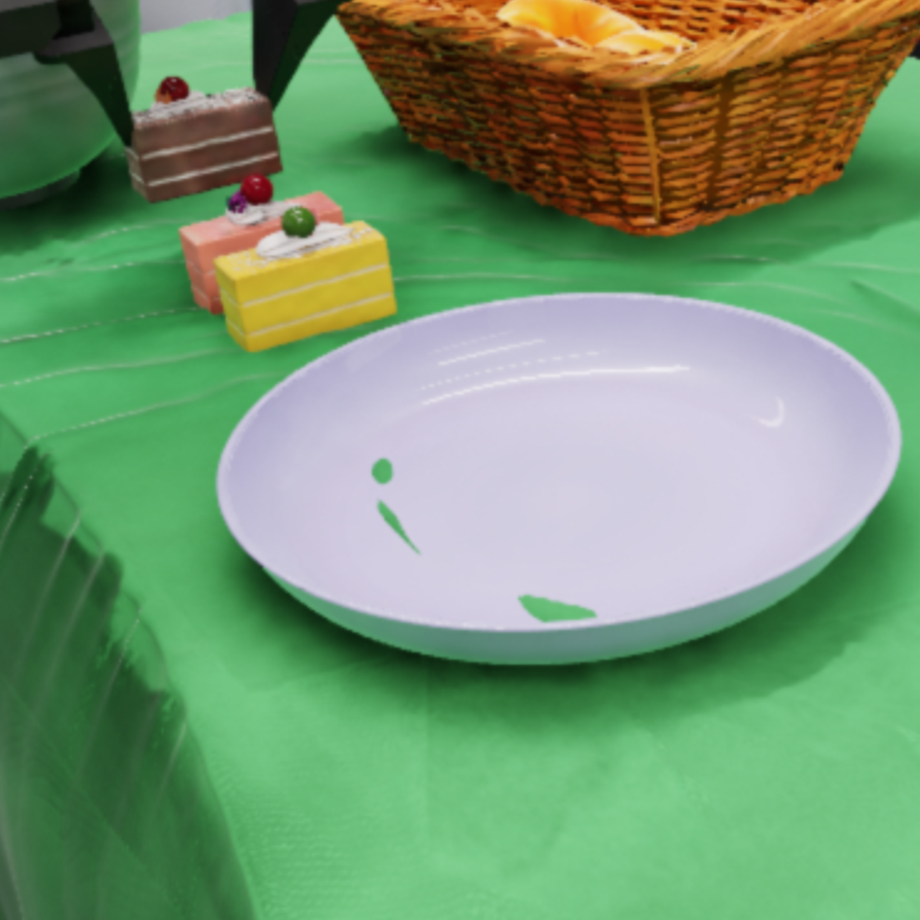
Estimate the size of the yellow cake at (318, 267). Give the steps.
True size ~ 6.6 cm
Edges: (220, 292), (386, 250)
Size in pixels = sqrt((386 - 220)**2 + (292 - 250)**2) = 171 px
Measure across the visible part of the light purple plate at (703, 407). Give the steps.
True size ~ 19.5 cm
Edges: (221, 509), (899, 448)
Size in pixels = sqrt((899 - 221)**2 + (509 - 448)**2) = 681 px
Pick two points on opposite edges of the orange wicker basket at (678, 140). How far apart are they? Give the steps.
True size ~ 27.0 cm
Edges: (342, 29), (874, 105)
Size in pixels = sqrt((874 - 342)**2 + (105 - 29)**2) = 537 px
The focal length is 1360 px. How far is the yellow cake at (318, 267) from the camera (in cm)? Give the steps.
Distance = focal length * true size / size in pixels = 1360 * 6.6 / 171 = 52.5 cm
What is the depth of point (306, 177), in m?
0.699
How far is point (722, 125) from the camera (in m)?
0.559
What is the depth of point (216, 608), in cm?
38.7
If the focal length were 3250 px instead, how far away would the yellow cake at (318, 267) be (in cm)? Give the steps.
Distance = focal length * true size / size in pixels = 3250 * 6.6 / 171 = 125.4 cm
